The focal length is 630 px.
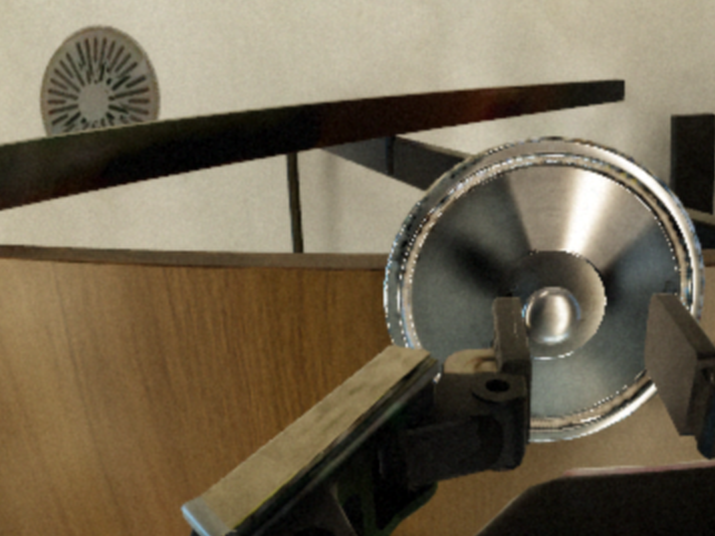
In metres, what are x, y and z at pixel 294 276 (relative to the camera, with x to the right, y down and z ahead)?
(-0.019, 0.003, 0.191)

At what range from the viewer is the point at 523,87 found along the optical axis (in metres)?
0.58

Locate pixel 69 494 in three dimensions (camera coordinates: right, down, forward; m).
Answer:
(-0.125, 0.098, 0.243)

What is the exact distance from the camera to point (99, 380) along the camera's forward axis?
218mm

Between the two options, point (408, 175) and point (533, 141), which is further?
point (408, 175)

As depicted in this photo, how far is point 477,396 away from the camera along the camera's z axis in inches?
4.75

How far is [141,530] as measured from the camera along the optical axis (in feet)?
0.79

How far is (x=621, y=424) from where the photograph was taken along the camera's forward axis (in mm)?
191

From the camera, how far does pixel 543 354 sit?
182 mm

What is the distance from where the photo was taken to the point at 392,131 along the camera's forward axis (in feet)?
1.51

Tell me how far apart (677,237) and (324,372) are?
116mm

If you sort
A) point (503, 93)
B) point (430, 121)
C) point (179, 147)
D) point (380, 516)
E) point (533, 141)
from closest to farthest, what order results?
point (380, 516) → point (533, 141) → point (179, 147) → point (430, 121) → point (503, 93)

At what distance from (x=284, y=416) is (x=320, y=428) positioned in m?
0.12

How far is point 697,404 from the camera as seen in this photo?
0.12m

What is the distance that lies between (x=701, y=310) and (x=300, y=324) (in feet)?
0.41

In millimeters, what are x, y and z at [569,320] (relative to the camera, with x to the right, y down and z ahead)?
(58, 15, 167)

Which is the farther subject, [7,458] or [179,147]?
[179,147]

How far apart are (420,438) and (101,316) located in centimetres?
13.7

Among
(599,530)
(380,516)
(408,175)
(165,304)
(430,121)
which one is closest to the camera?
(599,530)

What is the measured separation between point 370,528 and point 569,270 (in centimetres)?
9.9

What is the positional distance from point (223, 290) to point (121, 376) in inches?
2.24

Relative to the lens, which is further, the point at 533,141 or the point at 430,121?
the point at 430,121

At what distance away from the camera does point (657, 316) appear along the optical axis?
0.15 m
